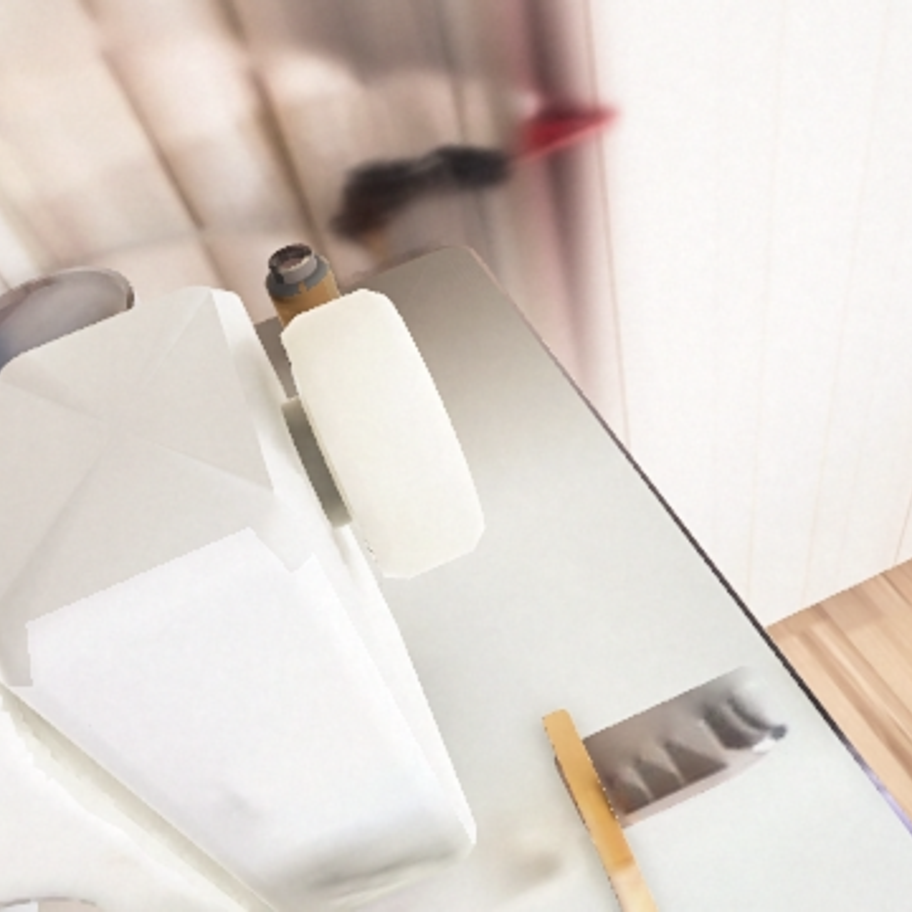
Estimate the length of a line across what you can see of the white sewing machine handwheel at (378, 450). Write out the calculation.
Real span: about 7.7 cm
Opposite edges: (317, 307), (430, 569)
Span in the image = sqrt((430 - 317)^2 + (569 - 307)^2) = 285 px
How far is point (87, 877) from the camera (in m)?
0.244
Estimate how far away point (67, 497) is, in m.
0.219
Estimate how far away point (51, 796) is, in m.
0.214
